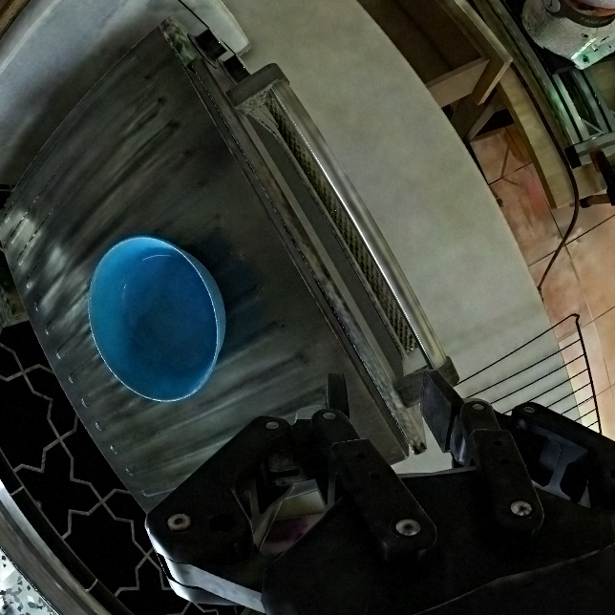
Camera-wise, the blue bowl near [138, 314] or point [584, 139], which is closer? Answer in a sentence.
The blue bowl near [138, 314] is nearer.
Depth of point [22, 226] from the viewer? Answer in a sentence.
Its depth is about 30.0 cm.
Give me the depth of point [359, 329]. Tell me briefly.
About 23.9 cm.
Check which of point [484, 377] and point [243, 95] is farther from the camera. Answer in a sentence.
Point [484, 377] is deeper.
From this vantage point, how far off is point [56, 154]? Tell me briefly.
Around 27.2 cm.
